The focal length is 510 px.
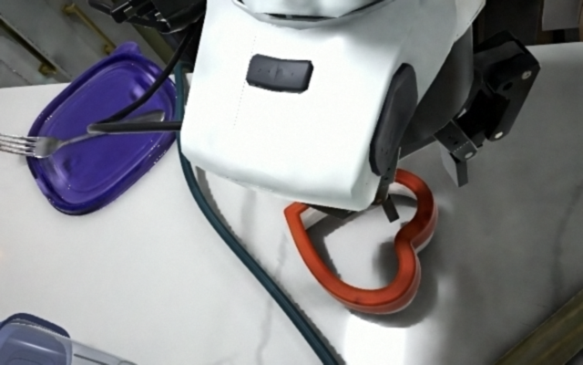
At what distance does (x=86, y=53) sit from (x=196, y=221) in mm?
843

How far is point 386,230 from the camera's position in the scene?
1.250 feet

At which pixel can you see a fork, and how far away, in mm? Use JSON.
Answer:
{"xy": [52, 143], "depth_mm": 546}

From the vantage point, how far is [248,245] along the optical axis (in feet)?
1.363

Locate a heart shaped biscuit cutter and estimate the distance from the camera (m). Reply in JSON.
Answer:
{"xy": [344, 292], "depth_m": 0.329}

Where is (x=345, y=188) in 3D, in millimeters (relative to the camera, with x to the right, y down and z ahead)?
(15, 2, 138)

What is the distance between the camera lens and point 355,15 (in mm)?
140

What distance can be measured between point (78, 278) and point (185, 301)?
11.6 centimetres

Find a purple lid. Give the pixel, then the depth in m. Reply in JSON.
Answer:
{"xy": [80, 173], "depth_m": 0.512}

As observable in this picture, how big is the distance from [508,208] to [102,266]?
340 millimetres

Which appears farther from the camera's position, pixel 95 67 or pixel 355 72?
pixel 95 67

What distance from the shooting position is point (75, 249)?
475mm

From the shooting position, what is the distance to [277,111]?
147mm

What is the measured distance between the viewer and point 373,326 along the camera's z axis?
35.4 centimetres

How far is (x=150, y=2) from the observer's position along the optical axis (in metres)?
0.242

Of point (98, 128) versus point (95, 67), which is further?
point (95, 67)

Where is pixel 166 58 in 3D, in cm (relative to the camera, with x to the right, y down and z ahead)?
(-34.5, -34.0, 140.8)

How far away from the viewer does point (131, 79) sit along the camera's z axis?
0.549m

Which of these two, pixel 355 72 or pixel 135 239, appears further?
pixel 135 239

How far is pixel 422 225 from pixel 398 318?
0.069 m
